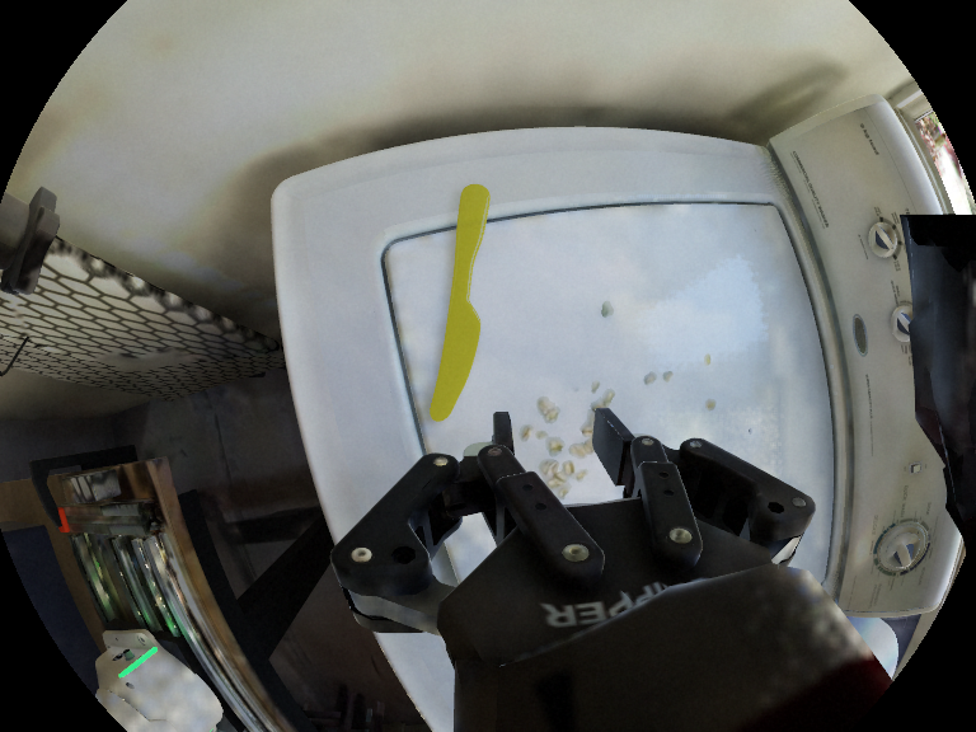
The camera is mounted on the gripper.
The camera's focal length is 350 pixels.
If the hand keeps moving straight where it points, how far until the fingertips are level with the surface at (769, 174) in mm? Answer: roughly 179 mm
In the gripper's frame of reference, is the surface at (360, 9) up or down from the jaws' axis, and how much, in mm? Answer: up 267 mm
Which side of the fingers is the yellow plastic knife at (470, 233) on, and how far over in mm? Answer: left 42 mm
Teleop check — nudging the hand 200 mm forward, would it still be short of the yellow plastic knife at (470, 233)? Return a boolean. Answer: false
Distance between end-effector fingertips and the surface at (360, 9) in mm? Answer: roughly 295 mm
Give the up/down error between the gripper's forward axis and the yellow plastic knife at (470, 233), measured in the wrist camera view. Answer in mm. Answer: up 100 mm
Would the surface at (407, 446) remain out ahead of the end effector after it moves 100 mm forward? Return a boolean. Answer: false
